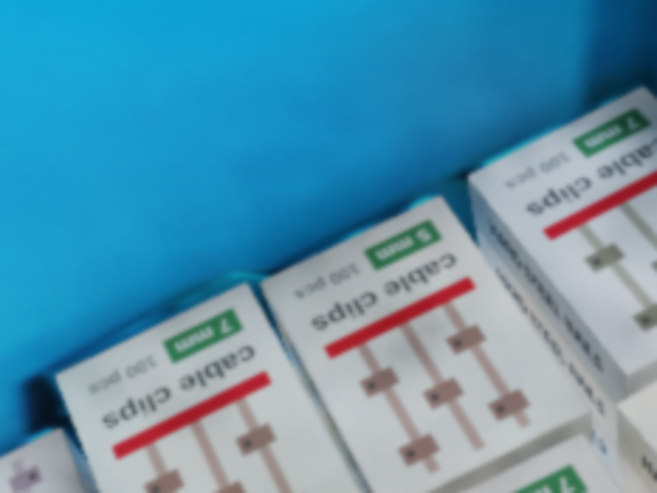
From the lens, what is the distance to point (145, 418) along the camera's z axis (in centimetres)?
38.4

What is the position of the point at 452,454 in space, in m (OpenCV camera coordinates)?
(0.035, 0.058, 0.354)

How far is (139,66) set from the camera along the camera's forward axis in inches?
13.36

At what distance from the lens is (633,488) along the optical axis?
377 mm

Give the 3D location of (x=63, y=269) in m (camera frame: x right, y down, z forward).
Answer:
(-0.078, 0.007, 0.376)

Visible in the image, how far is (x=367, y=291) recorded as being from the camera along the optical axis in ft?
1.299

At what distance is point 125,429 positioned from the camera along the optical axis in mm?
383

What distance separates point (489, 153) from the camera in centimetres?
42.2

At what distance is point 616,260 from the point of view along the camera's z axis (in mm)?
383

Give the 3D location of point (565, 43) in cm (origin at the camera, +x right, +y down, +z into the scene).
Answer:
(7.3, -6.2, 40.2)

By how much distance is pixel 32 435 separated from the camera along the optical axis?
1.378ft

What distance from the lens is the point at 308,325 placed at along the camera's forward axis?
0.392 m

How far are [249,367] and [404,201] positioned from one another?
7.8 cm
